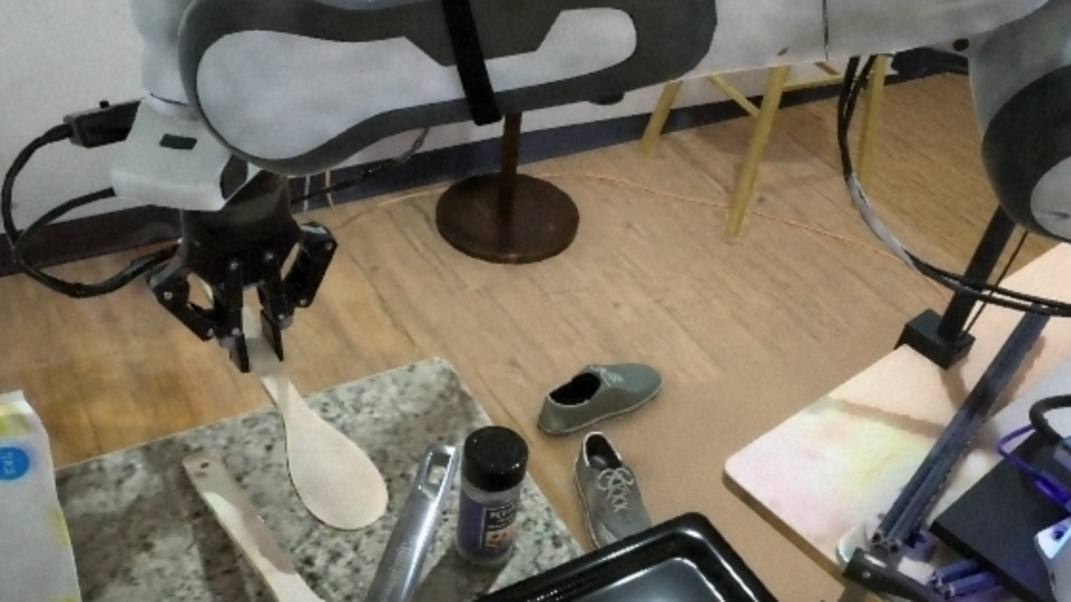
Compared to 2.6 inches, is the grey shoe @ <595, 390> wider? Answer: yes
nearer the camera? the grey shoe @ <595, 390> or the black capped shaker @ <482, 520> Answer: the black capped shaker
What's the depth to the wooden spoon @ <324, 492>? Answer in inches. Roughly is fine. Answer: 27 inches
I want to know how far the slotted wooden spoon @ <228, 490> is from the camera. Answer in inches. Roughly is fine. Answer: 30 inches
